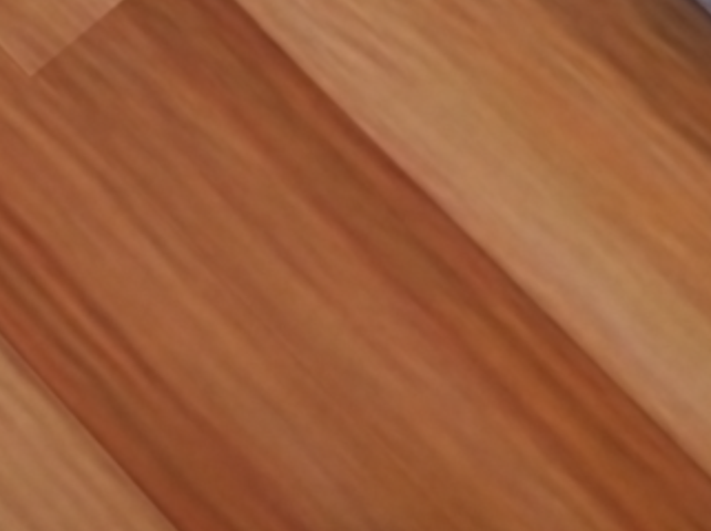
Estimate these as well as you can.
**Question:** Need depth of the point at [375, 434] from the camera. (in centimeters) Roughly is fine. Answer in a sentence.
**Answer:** The depth of the point at [375, 434] is 18 cm.

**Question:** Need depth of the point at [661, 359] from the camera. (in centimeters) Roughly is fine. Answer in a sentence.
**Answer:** The depth of the point at [661, 359] is 19 cm.

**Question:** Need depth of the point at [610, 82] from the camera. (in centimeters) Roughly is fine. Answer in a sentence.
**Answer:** The depth of the point at [610, 82] is 20 cm.

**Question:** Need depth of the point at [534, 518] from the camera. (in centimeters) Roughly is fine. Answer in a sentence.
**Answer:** The depth of the point at [534, 518] is 18 cm.

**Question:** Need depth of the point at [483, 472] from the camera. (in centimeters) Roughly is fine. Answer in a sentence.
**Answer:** The depth of the point at [483, 472] is 18 cm.

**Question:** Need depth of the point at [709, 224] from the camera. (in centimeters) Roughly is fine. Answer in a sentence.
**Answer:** The depth of the point at [709, 224] is 20 cm.

